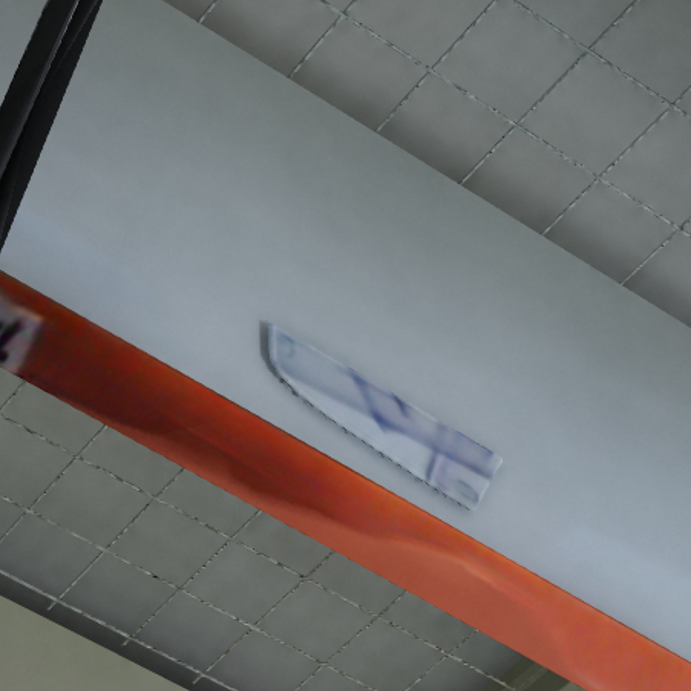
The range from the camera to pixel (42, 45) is 0.4 m.
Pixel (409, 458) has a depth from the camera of 1.2 m.
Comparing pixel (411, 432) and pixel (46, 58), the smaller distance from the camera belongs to pixel (46, 58).
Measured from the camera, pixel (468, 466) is 1.3 m away.
